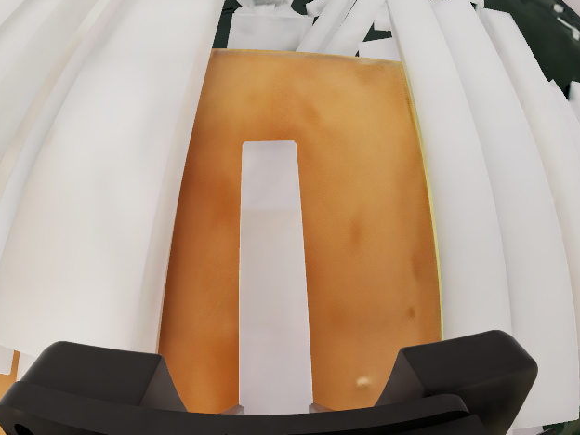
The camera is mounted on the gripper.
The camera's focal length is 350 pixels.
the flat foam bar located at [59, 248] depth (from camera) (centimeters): 15.8
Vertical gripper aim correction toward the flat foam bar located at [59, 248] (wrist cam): up
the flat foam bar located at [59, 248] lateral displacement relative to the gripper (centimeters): left: 11.1
